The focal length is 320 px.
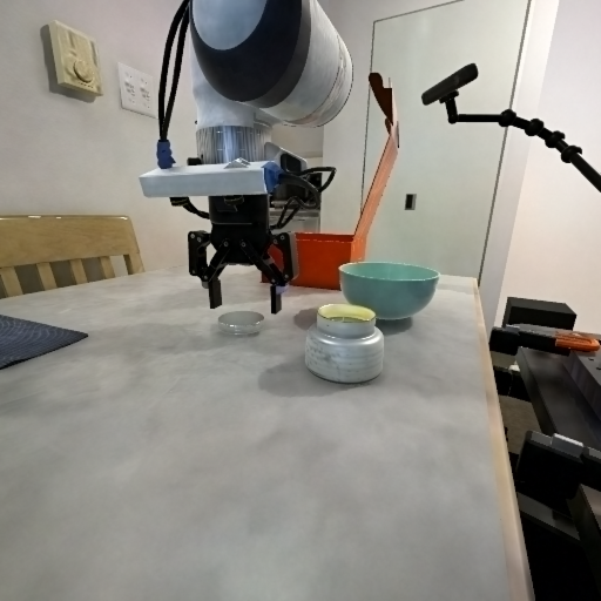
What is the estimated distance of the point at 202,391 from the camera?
0.937 ft

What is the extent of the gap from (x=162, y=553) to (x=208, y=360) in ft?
0.663

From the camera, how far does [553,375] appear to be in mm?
377

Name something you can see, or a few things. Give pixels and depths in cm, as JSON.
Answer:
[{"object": "orange box", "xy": [321, 254], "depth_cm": 64.5}, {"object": "dark blue placemat", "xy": [22, 340], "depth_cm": 37.5}, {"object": "mint green bowl", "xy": [391, 292], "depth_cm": 42.5}, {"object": "silver lid", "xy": [237, 318], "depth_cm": 43.5}]

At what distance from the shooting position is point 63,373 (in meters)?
0.310

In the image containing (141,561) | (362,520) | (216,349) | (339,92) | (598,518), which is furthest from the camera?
(216,349)

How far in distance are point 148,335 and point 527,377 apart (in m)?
0.480

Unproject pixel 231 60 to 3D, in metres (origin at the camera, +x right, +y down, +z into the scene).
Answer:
(-0.050, -0.174, 0.230)

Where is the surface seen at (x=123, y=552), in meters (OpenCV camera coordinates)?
(-0.085, 0.121, 0.152)

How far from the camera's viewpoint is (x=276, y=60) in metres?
0.230

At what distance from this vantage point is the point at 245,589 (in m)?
0.138

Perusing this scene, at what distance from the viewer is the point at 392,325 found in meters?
0.460

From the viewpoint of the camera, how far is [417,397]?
283 millimetres

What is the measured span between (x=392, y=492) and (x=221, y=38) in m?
0.321

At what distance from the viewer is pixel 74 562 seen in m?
0.147

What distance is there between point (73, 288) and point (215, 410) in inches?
21.48

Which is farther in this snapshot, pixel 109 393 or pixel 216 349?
pixel 216 349

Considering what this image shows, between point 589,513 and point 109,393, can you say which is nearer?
point 589,513
